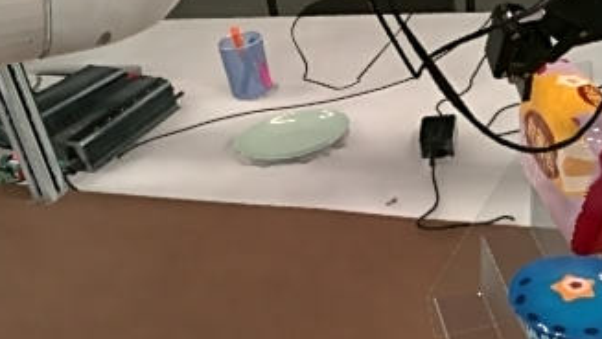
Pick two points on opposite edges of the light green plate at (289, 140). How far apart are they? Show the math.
Real size ≈ 18.9 cm
Edges: (234, 146), (349, 123)
Size in pixels = √((349 - 234)² + (146 - 123)²) = 117 px
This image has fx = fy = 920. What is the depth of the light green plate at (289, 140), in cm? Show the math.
Depth = focal length · real size / size in pixels = 920 · 18.9 / 117 = 148.6 cm
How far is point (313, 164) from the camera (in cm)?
141.6
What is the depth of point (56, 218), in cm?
141.0
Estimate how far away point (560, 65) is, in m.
0.833
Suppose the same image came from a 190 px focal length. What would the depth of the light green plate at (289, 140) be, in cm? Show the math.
Depth = focal length · real size / size in pixels = 190 · 18.9 / 117 = 30.7 cm
